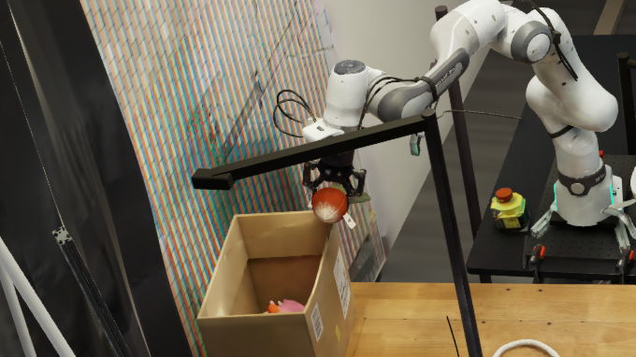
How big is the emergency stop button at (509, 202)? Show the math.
Actual size ~ 11.8 cm
Opposite edges: (508, 187), (511, 232)
Apparent size = sqrt((511 - 508)**2 + (232 - 187)**2) = 45 px
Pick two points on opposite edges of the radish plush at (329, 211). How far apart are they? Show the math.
Actual size ~ 7.3 cm
Opposite edges: (318, 218), (346, 202)
Apparent size = sqrt((346 - 318)**2 + (218 - 202)**2) = 32 px
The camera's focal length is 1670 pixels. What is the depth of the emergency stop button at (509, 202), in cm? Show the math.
Depth = focal length * actual size / apparent size = 1670 * 11.8 / 45 = 437.9 cm
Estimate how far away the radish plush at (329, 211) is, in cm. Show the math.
Depth = focal length * actual size / apparent size = 1670 * 7.3 / 32 = 381.0 cm
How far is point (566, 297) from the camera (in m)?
4.048
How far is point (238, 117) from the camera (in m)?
4.582
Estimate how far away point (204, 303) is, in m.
3.801
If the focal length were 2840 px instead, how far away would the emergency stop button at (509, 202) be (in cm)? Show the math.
Depth = focal length * actual size / apparent size = 2840 * 11.8 / 45 = 744.7 cm
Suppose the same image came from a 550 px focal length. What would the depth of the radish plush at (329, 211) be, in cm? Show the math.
Depth = focal length * actual size / apparent size = 550 * 7.3 / 32 = 125.5 cm
